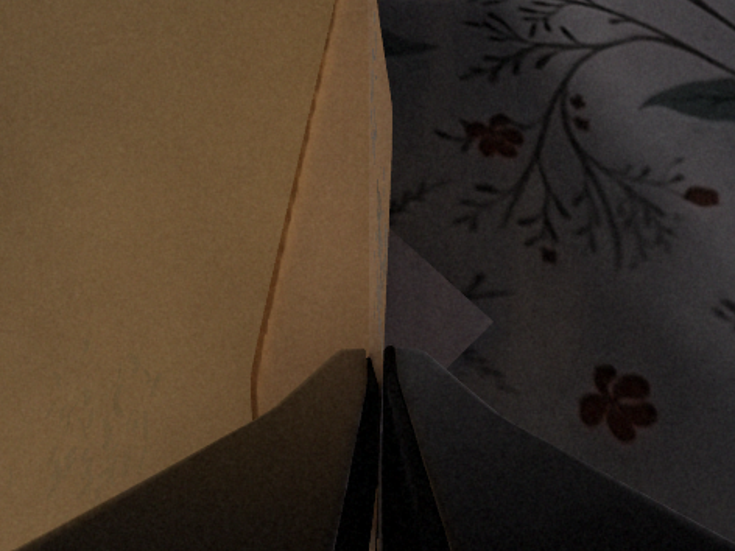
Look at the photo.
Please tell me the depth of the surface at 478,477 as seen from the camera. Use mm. approx. 65 mm
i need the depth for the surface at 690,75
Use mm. approx. 267 mm
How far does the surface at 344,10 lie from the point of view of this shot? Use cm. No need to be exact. approx. 19 cm
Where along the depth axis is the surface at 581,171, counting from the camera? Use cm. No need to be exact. approx. 24 cm
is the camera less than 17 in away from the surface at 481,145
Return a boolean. true
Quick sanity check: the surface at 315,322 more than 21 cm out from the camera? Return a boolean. false
